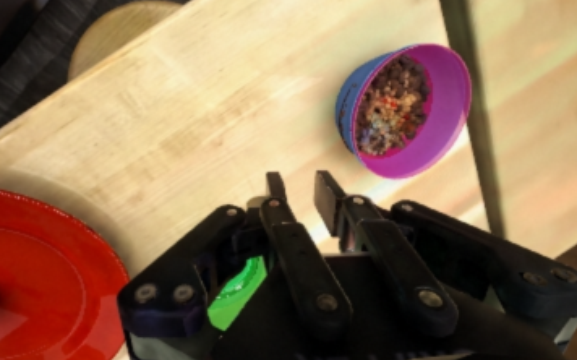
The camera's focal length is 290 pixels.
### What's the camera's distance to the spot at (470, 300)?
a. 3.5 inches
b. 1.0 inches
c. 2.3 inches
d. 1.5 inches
a

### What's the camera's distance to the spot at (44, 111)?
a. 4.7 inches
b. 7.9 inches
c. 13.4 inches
b

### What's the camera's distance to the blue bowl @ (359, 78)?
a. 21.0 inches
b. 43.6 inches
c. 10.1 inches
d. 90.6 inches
c

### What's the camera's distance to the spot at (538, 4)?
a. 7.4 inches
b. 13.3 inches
b

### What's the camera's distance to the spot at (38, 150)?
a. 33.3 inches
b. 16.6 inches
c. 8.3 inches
c

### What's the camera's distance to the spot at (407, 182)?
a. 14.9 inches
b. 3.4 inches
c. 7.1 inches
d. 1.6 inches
a

